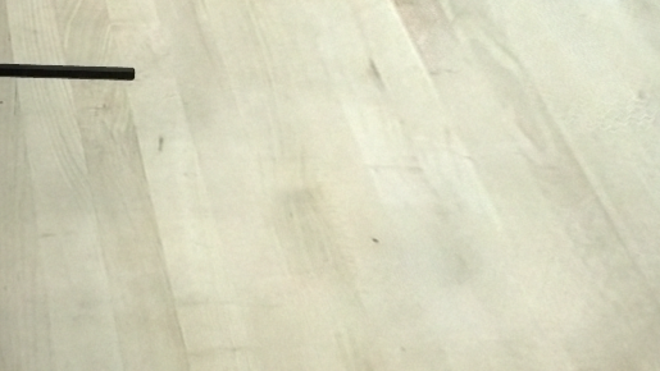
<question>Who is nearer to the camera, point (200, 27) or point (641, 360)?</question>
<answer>point (641, 360)</answer>
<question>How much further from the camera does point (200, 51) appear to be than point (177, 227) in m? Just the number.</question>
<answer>0.2</answer>
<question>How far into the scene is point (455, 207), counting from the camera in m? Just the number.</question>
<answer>1.3</answer>
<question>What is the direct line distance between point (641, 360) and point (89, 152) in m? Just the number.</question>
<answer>0.4</answer>
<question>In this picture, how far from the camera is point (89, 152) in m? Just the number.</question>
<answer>1.3</answer>
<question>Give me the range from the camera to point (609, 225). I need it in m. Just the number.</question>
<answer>1.3</answer>
